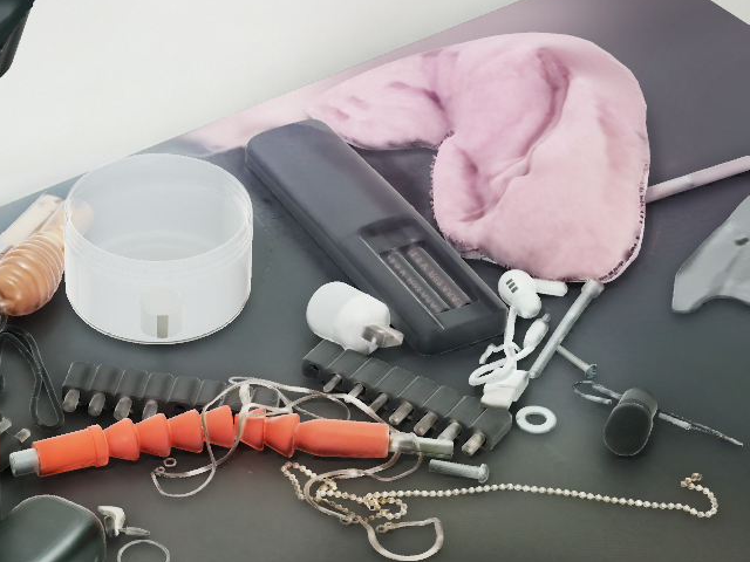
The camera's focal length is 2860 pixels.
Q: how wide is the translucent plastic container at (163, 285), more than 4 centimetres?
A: yes
